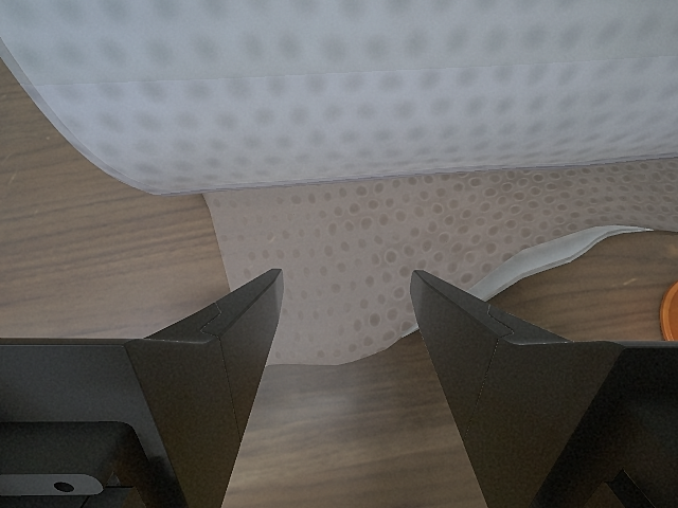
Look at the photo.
**Can you tell if the surface at (28,162) is closer to the camera than the surface at (247,336)?
a: No
b: Yes**
a

**Looking at this photo, is the surface at (14,436) or the surface at (16,260) farther from where the picture was taken?
a: the surface at (16,260)
b: the surface at (14,436)**
a

**depth of the surface at (183,236)
a: 6 inches
b: 4 inches
c: 16 inches
d: 10 inches**
a

**Depth of the surface at (524,265) from the viewer?
a: 3 inches
b: 6 inches
c: 9 inches**
b

